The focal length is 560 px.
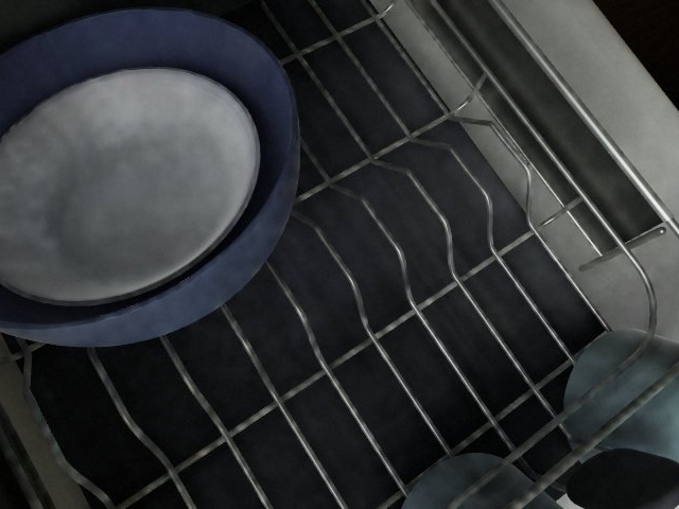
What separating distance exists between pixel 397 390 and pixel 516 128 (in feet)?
0.57

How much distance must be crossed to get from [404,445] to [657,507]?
137mm

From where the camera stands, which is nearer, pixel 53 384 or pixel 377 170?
pixel 53 384

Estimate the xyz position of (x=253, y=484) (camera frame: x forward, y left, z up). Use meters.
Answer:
(0.275, 0.042, -0.113)

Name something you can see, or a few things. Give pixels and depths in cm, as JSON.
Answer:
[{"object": "blue bowl", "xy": [41, 197], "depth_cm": 28.6}, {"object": "dish rack", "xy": [484, 50], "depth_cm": 32.4}]

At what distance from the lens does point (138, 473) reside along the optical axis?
29.7 cm

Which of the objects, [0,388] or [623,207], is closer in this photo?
[623,207]

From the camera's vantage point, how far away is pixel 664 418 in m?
0.26

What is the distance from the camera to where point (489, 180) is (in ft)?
1.20

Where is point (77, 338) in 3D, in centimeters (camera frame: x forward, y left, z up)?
(20.4, 9.5, -3.1)

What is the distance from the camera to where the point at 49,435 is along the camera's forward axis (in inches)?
9.55

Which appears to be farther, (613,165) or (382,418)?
(382,418)

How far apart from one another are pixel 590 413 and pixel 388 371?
4.37 inches

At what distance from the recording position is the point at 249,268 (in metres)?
0.22

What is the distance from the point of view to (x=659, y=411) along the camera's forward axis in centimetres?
25.8

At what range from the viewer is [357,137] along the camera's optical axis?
1.107 feet

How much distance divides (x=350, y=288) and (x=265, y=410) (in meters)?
0.09

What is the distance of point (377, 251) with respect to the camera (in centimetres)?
34.9
